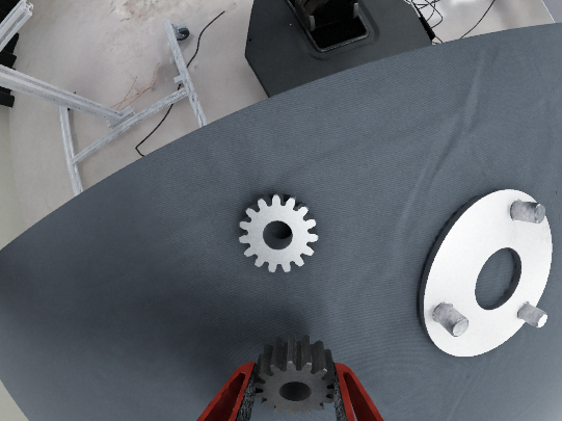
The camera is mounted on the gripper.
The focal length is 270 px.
1. I need the distance from the fingertips to the silver carrier plate at [454, 295]. Round it.
Around 12 centimeters to the silver carrier plate at [454, 295].
